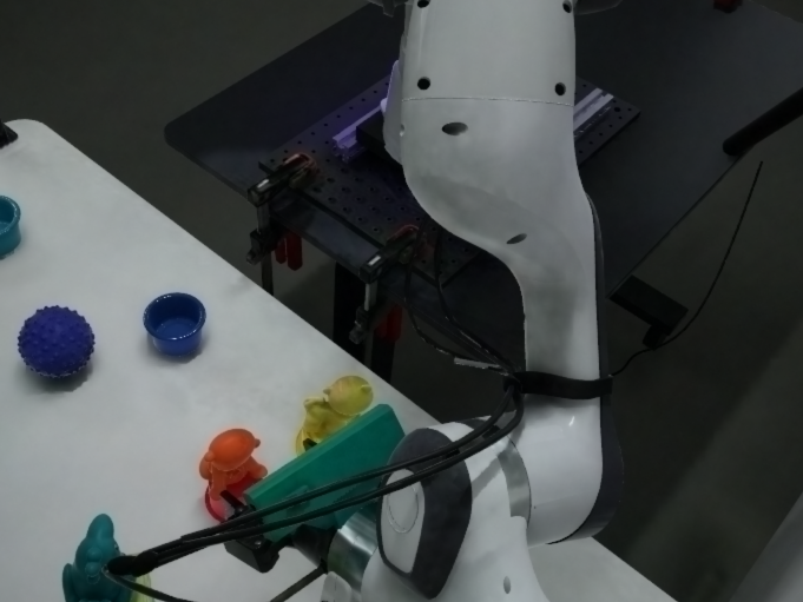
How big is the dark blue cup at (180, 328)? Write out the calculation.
Real span ≈ 7.9 cm
Opposite edges: (163, 294), (192, 352)
Span in the image = √((192 - 163)² + (352 - 294)²) = 65 px
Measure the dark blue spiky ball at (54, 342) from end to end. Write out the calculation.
Real span ≈ 8.2 cm
Opposite edges: (29, 365), (84, 317)
Span in the image = √((84 - 29)² + (365 - 317)²) = 73 px
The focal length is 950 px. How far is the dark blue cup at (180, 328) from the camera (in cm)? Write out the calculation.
Depth = focal length × real span / span in the image = 950 × 7.9 / 65 = 115.5 cm
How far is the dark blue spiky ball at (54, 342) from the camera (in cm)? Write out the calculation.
Depth = focal length × real span / span in the image = 950 × 8.2 / 73 = 106.7 cm
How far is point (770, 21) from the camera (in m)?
1.536
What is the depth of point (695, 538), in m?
1.737
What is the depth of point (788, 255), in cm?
221.4
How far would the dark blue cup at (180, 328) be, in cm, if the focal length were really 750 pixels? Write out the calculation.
Depth = focal length × real span / span in the image = 750 × 7.9 / 65 = 91.2 cm
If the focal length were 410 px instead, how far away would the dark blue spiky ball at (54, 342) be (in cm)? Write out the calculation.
Depth = focal length × real span / span in the image = 410 × 8.2 / 73 = 46.1 cm
